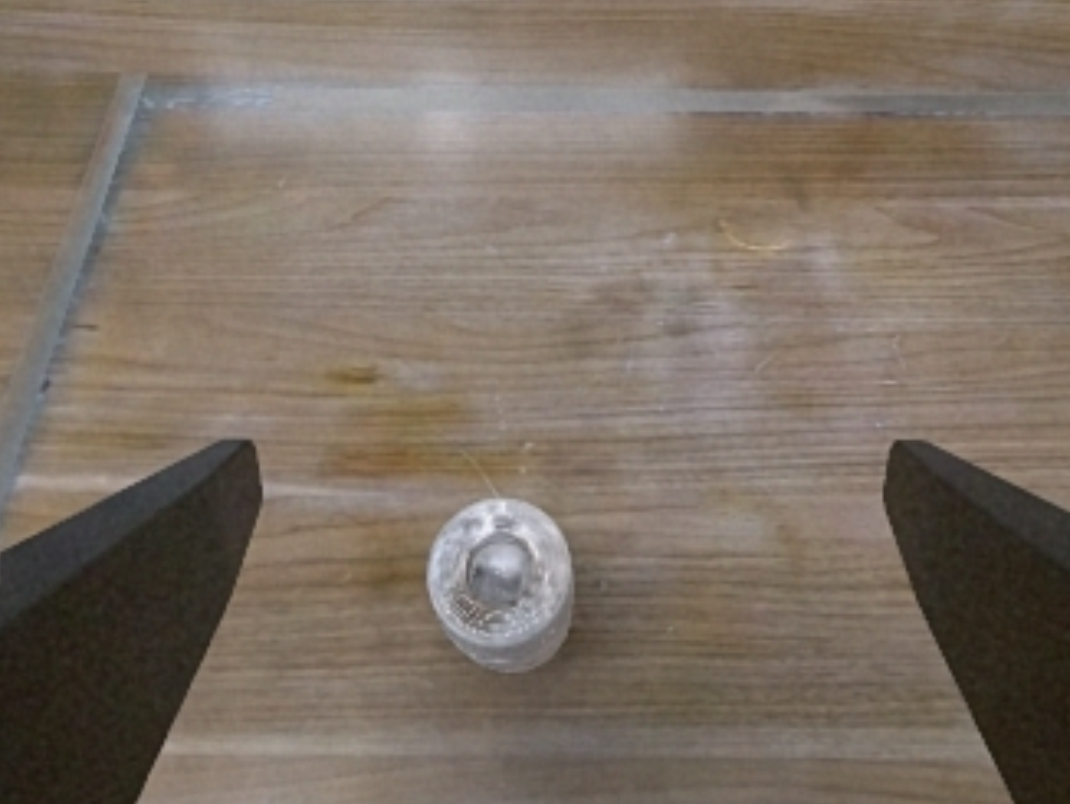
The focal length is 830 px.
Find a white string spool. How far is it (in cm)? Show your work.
Location: (500, 549)
Endpoints: (426, 585), (574, 585)
Span in the image = 574 - 426 = 148 px
Real span ~ 4.9 cm
Depth = focal length * real span / span in the image = 830 * 4.9 / 148 = 27.5 cm
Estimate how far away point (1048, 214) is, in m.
0.48
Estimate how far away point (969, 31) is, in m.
0.56
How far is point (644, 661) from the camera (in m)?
0.35
